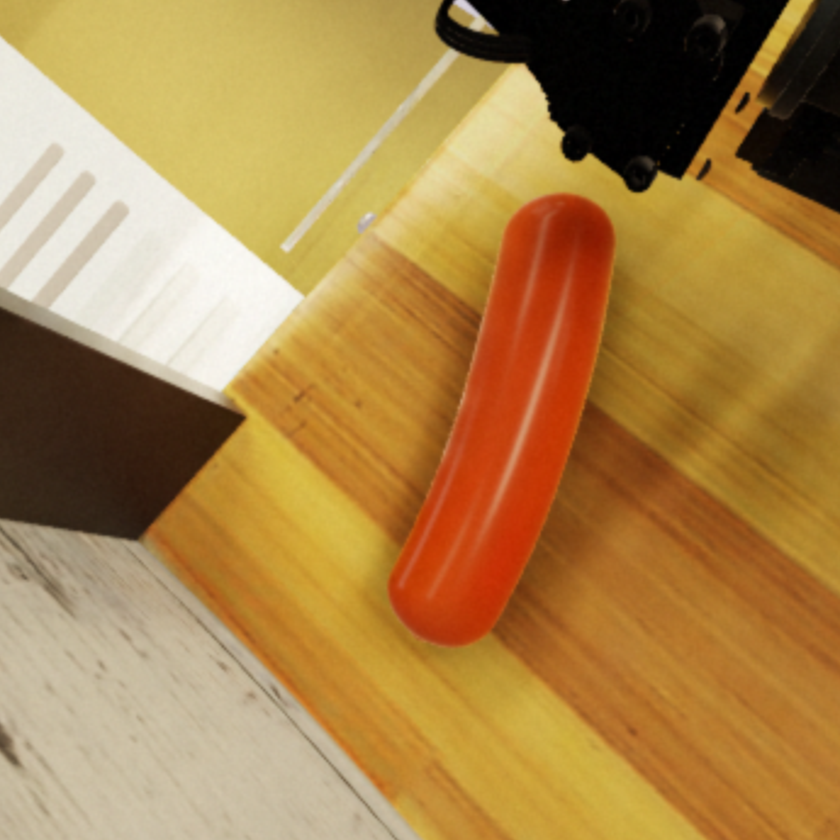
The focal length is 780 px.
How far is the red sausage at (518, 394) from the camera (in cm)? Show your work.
True span ≈ 10.7 cm
Edges: (436, 644), (584, 197)
Span in pixels = √((584 − 436)² + (644 − 197)²) = 471 px
Depth = focal length × true span ÷ span in pixels = 780 × 10.7 ÷ 471 = 17.7 cm
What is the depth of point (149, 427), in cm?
19.1
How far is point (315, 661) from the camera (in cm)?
20.5
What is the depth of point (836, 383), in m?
0.18
